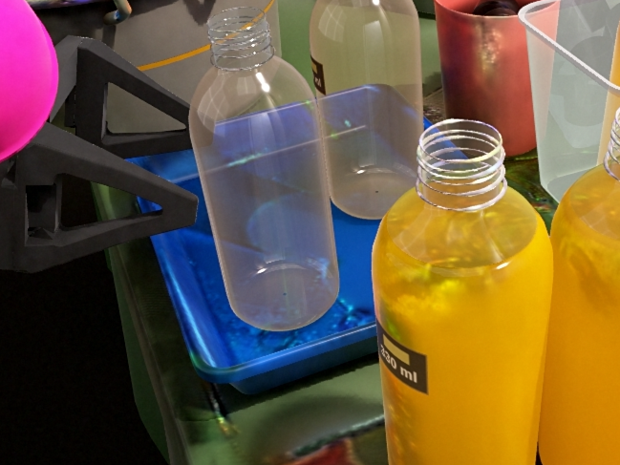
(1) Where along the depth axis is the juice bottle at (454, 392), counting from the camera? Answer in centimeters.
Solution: 28.7
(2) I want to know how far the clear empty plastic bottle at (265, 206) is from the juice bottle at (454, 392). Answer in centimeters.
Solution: 13.6
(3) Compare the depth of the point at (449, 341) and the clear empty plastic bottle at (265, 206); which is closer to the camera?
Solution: point at (449, 341)
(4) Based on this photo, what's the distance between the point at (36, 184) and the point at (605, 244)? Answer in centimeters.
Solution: 22.1
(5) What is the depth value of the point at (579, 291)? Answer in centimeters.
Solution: 27.8
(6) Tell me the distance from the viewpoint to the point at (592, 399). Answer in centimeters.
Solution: 29.9
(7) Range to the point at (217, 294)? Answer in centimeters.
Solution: 46.8
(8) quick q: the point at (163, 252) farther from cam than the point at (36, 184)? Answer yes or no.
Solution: Yes
